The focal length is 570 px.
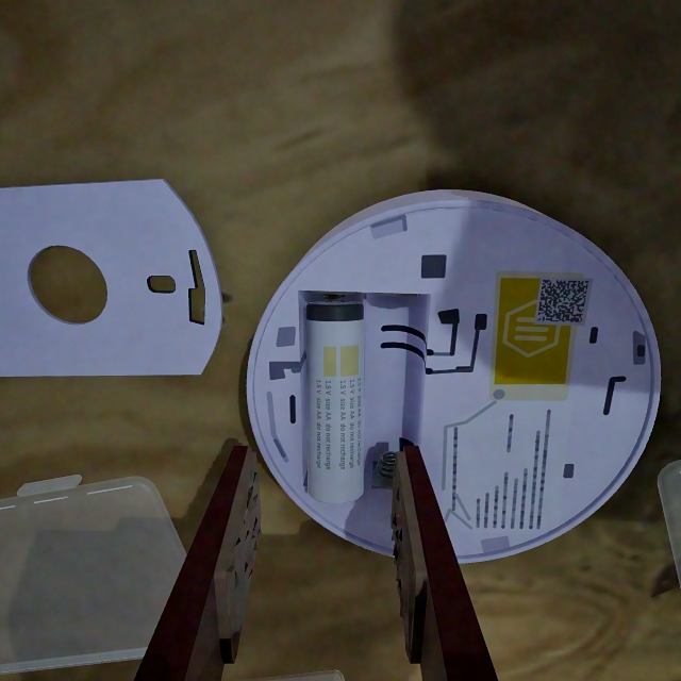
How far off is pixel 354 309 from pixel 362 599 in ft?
0.433

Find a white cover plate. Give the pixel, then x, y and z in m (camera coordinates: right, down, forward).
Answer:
(125,253), at (-0.064, -0.026, 0.169)

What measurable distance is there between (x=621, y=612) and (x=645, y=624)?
1.0 centimetres

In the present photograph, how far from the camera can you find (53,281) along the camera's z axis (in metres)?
0.176

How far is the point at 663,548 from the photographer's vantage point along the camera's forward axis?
195 mm

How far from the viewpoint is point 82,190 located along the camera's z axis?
0.162 m

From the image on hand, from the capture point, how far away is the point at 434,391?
0.136 m

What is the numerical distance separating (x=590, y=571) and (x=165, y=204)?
18.8 cm

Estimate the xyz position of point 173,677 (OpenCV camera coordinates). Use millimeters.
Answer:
(-23, 47, 80)

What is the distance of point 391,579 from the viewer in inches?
8.19

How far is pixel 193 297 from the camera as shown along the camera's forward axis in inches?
6.84

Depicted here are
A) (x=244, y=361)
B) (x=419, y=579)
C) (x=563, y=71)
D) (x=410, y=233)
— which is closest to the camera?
(x=419, y=579)

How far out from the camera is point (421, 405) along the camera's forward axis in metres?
0.143

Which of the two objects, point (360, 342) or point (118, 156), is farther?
point (118, 156)

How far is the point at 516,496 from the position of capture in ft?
0.476

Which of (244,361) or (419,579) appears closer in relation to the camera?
(419,579)

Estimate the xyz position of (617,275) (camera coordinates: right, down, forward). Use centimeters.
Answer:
(5.9, -1.4, 12.0)

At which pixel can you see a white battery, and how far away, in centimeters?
(341, 359), 13.2 centimeters

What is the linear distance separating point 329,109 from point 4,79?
89 mm
